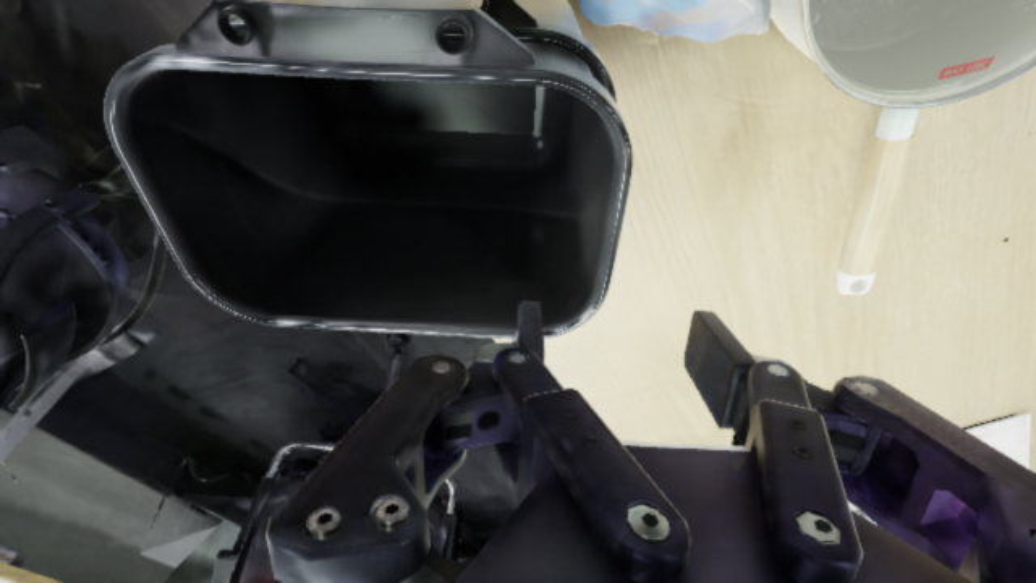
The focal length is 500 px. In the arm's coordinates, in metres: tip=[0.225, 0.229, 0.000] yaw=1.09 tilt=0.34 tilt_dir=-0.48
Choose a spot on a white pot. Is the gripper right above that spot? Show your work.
White pot: at (883, 203)
Spot straight below the gripper: (591, 193)
Offset right in the image ≈ 0.211 m
Offset up in the image ≈ -0.046 m
Image right, in the arm's axes = (cos(yaw), sin(yaw)) = (cos(1.09), sin(1.09)) = (0.462, 0.887)
Image up, in the arm's axes = (-sin(yaw), cos(yaw)) = (-0.887, 0.462)
Move = offset right × image right + offset up × image up = 0.211 × (0.462, 0.887) + (-0.046) × (-0.887, 0.462) = (0.138, 0.166) m
New position = tip + move = (0.225, 0.229) + (0.138, 0.166) = (0.363, 0.395) m
Distance to move = √(0.138² + 0.166²) = 0.216 m
Lined up (within 0.02 m)? 0.216 ≥ 0.02, so no
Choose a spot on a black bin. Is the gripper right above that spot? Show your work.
Black bin: at (350, 154)
Spot straight below the gripper: (591, 193)
Offset right in the image ≈ -0.155 m
Offset up in the image ≈ -0.042 m (as if seen from straight overhead; perspective puts the point's pixel above the landing spot)
Image right, in the arm's axes = (cos(yaw), sin(yaw)) = (cos(1.09), sin(1.09)) = (0.462, 0.887)
Image up, in the arm's axes = (-sin(yaw), cos(yaw)) = (-0.887, 0.462)
Move = offset right × image right + offset up × image up = -0.155 × (0.462, 0.887) + (-0.042) × (-0.887, 0.462) = (-0.034, -0.157) m
New position = tip + move = (0.225, 0.229) + (-0.034, -0.157) = (0.191, 0.072) m
Distance to move = √((-0.034)² + (-0.157)²) = 0.161 m
Lined up (within 0.02 m)? 0.161 ≥ 0.02, so no
